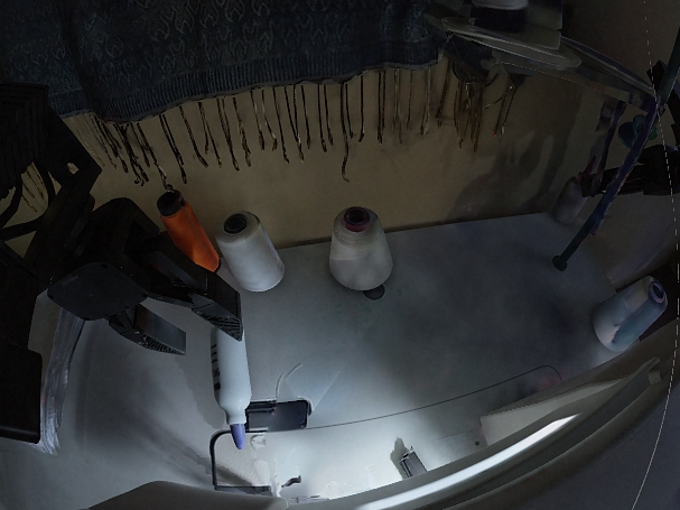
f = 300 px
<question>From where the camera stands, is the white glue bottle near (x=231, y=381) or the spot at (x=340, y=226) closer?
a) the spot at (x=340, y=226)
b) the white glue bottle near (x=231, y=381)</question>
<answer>b</answer>
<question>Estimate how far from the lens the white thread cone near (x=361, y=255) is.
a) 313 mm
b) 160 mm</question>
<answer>a</answer>
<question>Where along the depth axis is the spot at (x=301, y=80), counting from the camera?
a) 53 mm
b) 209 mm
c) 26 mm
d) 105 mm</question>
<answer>b</answer>
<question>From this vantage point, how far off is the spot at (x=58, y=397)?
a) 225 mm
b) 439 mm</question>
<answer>a</answer>
